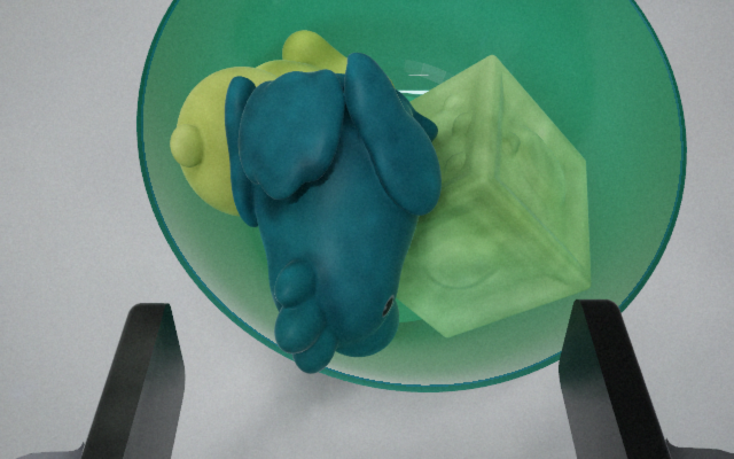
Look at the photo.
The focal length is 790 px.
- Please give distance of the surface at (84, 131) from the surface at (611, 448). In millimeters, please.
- 244 mm
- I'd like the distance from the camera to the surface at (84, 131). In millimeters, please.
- 299 mm
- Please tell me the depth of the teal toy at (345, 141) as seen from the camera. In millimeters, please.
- 187 mm
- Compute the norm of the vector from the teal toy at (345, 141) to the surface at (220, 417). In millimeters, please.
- 128 mm
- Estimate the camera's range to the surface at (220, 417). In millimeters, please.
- 271 mm
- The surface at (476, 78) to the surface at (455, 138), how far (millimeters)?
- 22 mm
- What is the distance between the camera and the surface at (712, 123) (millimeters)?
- 314 mm
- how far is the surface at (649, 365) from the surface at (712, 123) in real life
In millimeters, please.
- 102 mm
